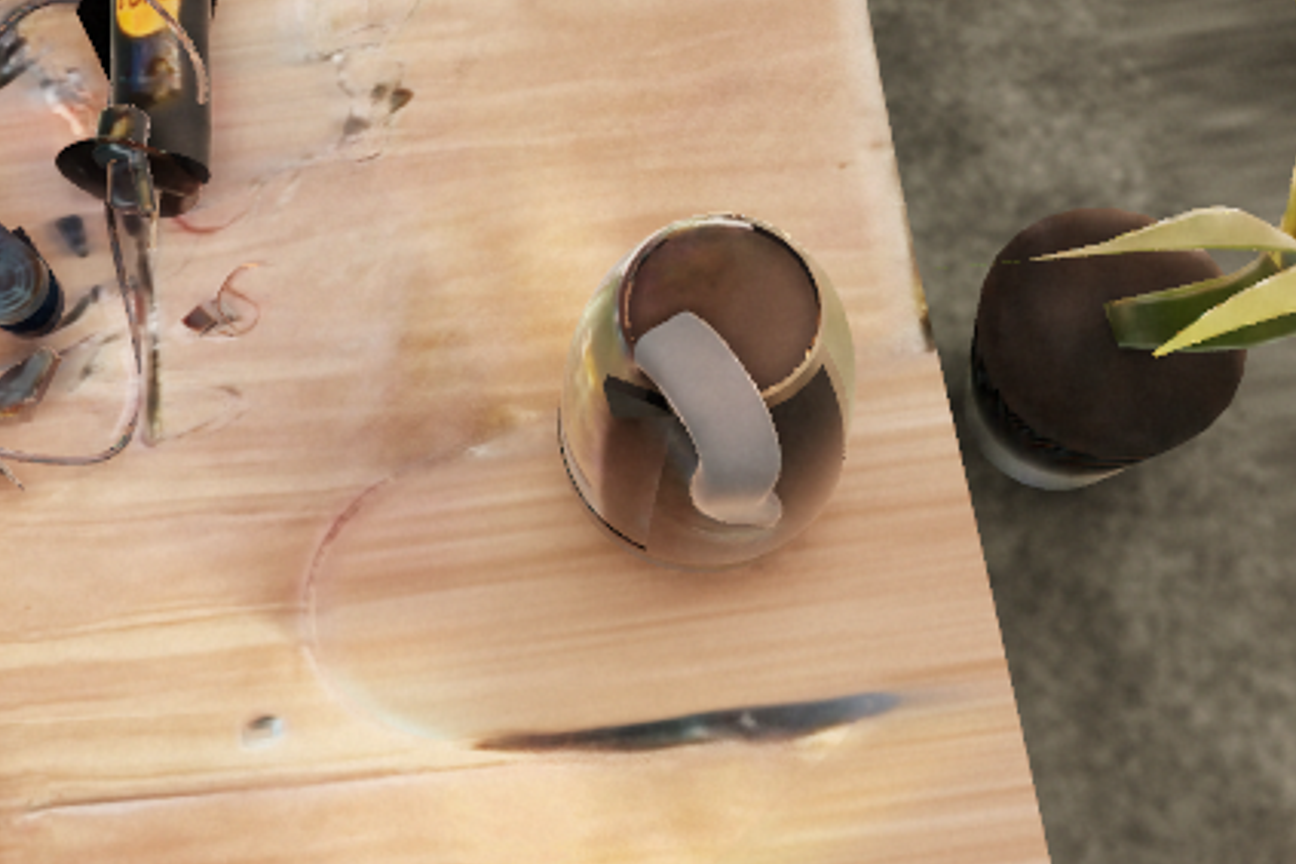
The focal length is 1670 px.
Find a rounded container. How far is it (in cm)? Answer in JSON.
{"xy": [687, 375], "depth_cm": 70.3}
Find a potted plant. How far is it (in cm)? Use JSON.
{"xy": [1101, 335], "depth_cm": 139.3}
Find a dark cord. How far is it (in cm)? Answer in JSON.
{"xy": [10, 402], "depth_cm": 94.3}
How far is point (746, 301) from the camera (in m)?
0.741
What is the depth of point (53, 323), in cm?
97.0
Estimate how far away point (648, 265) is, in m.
0.751
